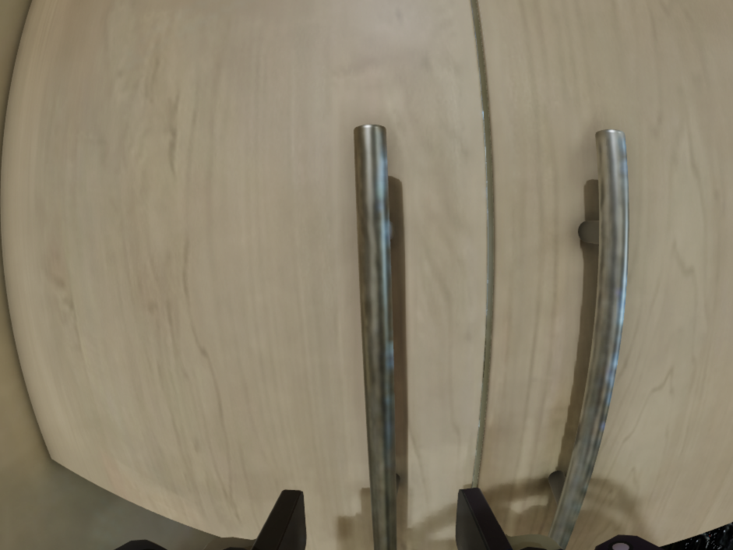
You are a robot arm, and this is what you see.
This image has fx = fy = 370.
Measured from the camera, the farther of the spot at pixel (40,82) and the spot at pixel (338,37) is the spot at pixel (40,82).
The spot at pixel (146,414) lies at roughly 20.4 centimeters from the camera.
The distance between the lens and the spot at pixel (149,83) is 17.1 centimeters.
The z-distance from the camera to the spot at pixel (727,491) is 13.4 centimeters.
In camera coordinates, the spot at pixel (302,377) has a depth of 17.5 centimeters.
